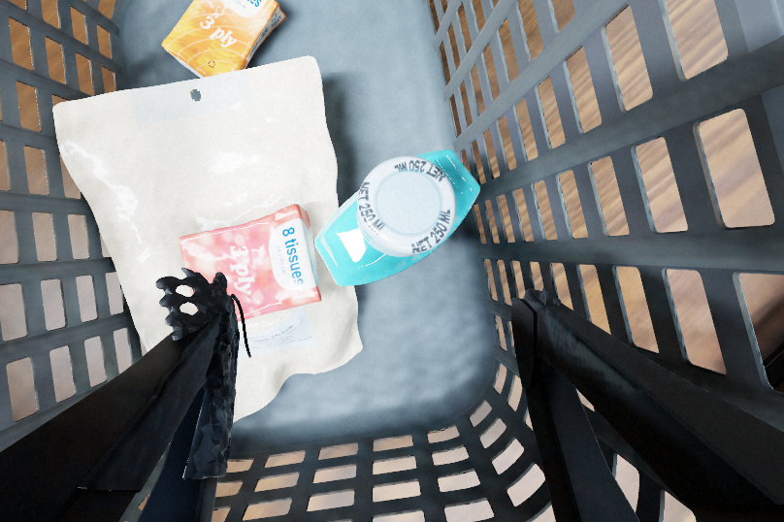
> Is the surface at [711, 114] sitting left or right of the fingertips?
right
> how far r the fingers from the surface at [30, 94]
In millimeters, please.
403
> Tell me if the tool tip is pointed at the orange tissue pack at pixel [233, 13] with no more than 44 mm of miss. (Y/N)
N
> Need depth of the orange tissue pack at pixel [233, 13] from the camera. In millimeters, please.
306
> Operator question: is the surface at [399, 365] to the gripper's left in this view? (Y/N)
N
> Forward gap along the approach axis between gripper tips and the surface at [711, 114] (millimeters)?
16
